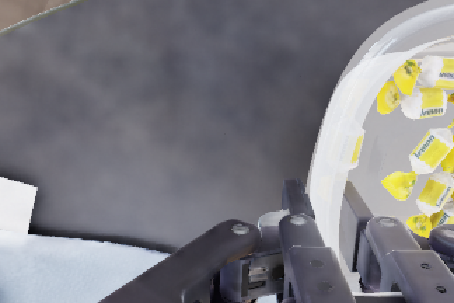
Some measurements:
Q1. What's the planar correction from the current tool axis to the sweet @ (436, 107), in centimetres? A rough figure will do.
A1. right 6cm / up 3cm

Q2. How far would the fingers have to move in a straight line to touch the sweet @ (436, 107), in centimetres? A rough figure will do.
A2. 8cm

